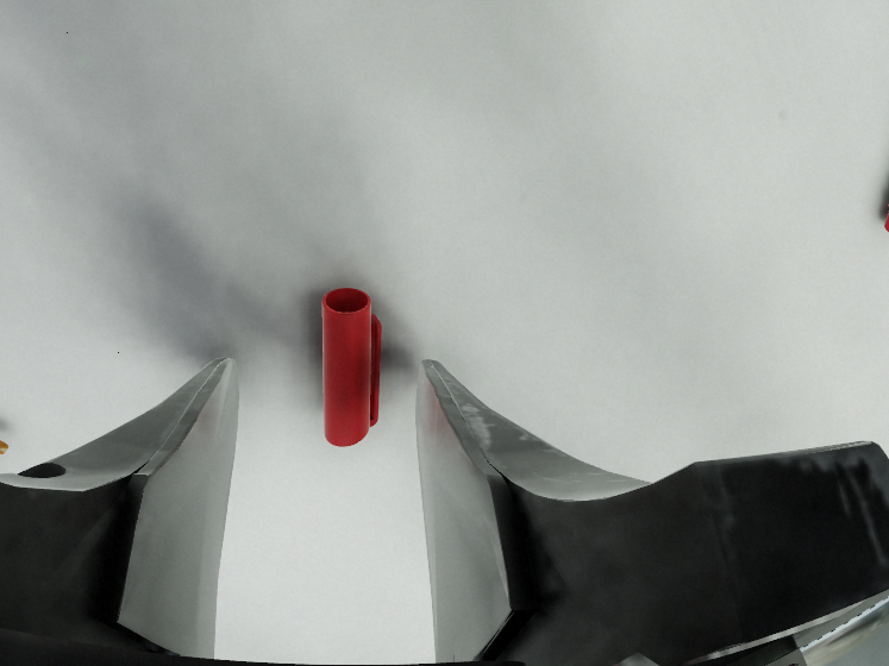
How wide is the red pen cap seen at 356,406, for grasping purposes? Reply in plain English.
About 0.6 inches across.
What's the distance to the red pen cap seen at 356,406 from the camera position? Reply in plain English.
I'd estimate 5.9 inches.
